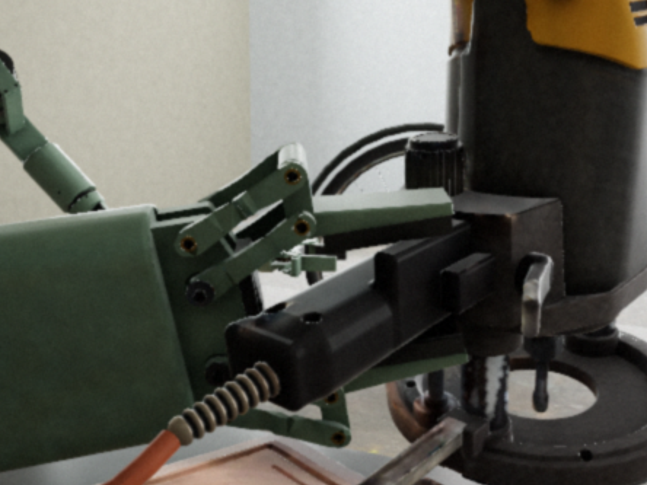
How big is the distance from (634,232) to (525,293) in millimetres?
86

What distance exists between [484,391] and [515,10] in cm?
16.5

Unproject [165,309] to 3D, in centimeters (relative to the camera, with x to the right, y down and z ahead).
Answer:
(-5.8, 2.5, 29.2)

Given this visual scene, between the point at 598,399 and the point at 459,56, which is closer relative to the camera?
the point at 459,56

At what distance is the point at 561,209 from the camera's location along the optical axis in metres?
0.32

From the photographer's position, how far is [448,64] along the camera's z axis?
0.35m

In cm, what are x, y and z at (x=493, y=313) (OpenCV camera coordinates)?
(7.0, 2.9, 31.9)

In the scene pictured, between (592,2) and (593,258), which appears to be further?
(593,258)

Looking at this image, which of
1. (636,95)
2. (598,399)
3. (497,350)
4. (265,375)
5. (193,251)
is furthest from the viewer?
(598,399)

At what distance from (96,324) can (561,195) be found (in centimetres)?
19.2

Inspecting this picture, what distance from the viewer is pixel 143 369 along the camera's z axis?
29.9cm

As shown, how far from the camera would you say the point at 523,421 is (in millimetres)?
380

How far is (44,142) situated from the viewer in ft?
4.08

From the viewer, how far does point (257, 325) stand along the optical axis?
0.27m

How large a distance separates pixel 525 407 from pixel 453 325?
1657 millimetres

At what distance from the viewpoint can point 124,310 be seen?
11.41 inches

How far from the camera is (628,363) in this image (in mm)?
426
